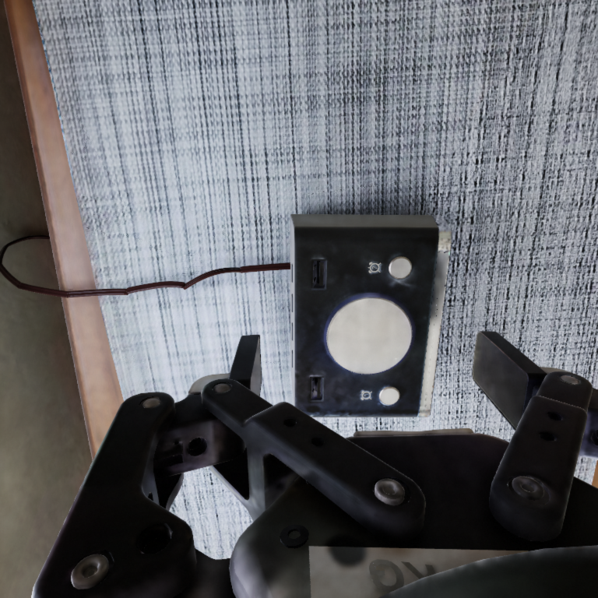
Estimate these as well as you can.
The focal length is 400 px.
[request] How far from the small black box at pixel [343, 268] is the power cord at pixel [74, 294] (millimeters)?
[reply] approx 173 mm
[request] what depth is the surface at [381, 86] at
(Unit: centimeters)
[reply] About 21.6 cm.
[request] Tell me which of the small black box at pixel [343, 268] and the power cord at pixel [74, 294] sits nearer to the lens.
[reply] The small black box is nearer.
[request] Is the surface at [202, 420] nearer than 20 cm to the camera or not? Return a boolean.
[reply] True
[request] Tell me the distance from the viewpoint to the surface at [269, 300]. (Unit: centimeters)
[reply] It's 25.4 cm away.
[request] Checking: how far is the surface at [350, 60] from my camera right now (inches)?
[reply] The camera is 8.4 in from the surface at [350, 60].
